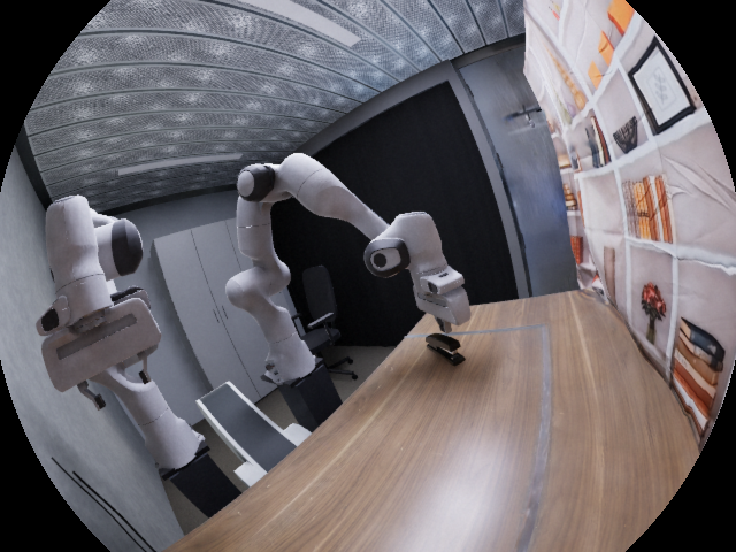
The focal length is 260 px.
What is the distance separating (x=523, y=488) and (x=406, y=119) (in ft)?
7.596

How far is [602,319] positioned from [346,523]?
72.3 cm

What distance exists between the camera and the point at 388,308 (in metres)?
2.598

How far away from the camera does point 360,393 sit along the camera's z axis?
622 millimetres

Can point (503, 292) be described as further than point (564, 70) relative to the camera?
Yes

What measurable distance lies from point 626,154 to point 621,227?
170 mm

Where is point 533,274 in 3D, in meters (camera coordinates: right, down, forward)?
(1.314, -0.014, 1.785)

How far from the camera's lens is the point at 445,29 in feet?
3.600

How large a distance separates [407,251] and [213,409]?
880 mm

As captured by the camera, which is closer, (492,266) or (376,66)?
(376,66)

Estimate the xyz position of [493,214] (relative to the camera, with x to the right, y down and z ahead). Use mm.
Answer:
(957, -467, 1780)

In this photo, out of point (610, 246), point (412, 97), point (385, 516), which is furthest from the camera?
point (412, 97)

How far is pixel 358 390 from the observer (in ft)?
2.105

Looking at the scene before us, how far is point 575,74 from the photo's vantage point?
0.307m

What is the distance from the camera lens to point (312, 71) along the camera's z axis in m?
1.320

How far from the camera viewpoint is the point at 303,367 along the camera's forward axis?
2.638 feet

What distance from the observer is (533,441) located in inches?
11.59
